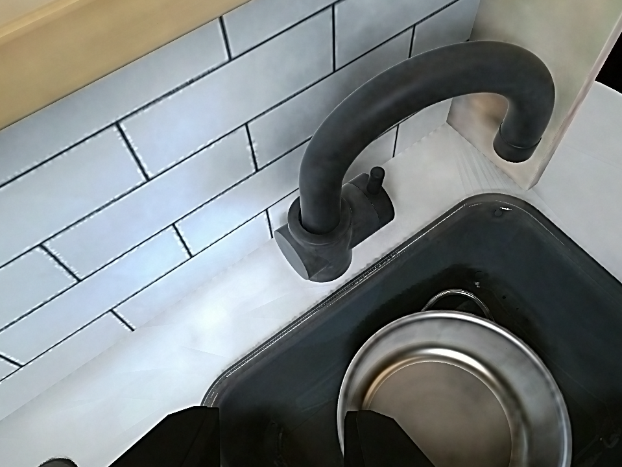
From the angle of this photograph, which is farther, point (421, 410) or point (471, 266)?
point (471, 266)

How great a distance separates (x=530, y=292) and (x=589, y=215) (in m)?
0.06

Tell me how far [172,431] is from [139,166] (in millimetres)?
129

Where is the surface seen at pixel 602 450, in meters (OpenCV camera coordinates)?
(0.172, 0.128, 0.320)

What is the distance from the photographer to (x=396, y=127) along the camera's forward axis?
1.079 feet

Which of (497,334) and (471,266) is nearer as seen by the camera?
(497,334)

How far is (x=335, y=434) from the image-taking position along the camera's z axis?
334 millimetres

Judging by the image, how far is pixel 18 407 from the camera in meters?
0.29

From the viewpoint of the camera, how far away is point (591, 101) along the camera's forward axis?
1.214 ft

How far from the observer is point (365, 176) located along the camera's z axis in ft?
1.00

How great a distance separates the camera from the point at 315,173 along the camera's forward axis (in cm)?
23.4

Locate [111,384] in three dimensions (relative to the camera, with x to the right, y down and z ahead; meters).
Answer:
(-0.110, 0.083, 0.297)

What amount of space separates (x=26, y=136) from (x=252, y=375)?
174mm

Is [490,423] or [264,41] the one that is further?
[490,423]

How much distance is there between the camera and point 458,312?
1.023ft

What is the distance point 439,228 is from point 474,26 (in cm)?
11.5

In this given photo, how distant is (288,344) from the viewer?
0.30 metres
